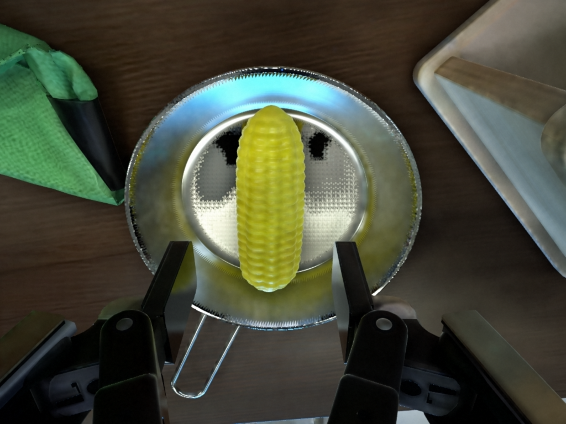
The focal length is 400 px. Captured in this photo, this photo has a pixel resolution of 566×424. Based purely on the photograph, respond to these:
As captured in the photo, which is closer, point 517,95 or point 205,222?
point 517,95

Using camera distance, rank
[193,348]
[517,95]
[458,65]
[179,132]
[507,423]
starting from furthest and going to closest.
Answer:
[193,348]
[179,132]
[458,65]
[517,95]
[507,423]

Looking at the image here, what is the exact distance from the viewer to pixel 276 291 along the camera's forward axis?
224 millimetres

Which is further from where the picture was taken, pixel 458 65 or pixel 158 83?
pixel 158 83

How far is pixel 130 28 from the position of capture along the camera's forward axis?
170 mm

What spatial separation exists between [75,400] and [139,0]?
0.150m

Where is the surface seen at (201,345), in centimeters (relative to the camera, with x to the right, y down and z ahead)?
(-5.2, 8.6, 25.7)

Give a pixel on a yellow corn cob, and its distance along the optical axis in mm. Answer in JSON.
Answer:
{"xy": [265, 177], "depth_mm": 166}

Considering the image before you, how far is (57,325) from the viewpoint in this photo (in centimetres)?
9.4

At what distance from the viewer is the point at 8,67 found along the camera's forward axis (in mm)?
151

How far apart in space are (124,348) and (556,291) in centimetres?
24.2

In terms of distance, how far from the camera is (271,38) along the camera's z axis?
0.563 feet

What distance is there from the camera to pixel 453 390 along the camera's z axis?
0.313ft

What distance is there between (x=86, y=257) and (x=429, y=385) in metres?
0.195

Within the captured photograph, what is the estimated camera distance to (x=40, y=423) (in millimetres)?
101

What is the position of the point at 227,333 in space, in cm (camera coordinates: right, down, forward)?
(-3.5, 7.6, 25.2)

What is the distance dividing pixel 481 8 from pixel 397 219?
0.312 feet

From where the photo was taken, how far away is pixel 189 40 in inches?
6.78
